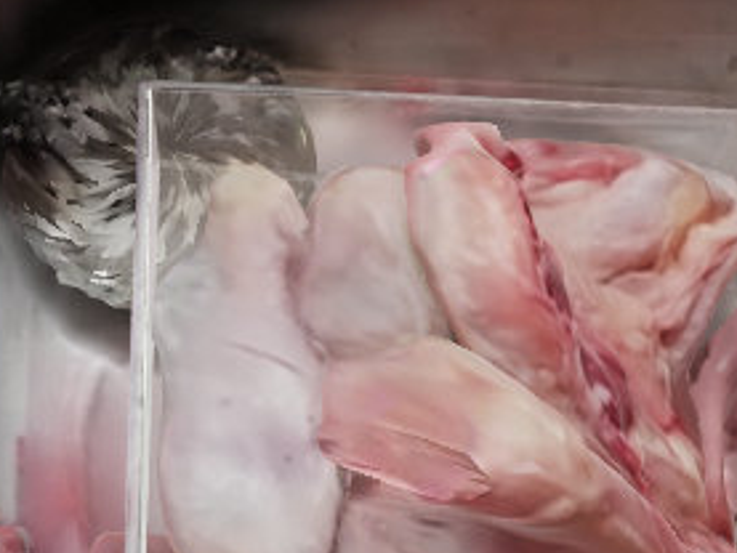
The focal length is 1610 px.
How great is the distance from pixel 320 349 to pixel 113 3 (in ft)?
0.543

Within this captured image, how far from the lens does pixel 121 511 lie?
0.504 m

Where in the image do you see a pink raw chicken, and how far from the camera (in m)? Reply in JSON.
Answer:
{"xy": [528, 362], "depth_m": 0.400}

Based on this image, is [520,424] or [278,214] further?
[278,214]

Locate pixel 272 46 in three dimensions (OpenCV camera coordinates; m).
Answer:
(-0.034, -0.081, 0.561)

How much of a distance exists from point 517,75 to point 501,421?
237 millimetres

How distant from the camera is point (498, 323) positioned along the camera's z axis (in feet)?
1.312

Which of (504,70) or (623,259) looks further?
(504,70)

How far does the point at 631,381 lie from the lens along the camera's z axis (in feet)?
1.515

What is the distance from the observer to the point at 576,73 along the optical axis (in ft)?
1.896

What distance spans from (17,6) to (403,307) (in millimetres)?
174

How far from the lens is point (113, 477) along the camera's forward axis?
0.508 m

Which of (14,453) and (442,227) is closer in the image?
(442,227)

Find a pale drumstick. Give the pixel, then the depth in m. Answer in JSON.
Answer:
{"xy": [259, 397], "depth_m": 0.427}

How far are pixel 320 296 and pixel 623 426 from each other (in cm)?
8.8

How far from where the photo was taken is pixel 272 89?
0.467 meters

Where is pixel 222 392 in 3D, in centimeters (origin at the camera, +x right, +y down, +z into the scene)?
(-3.9, 3.1, 43.2)

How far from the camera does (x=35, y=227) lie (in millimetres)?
502

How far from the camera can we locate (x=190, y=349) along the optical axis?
0.451m
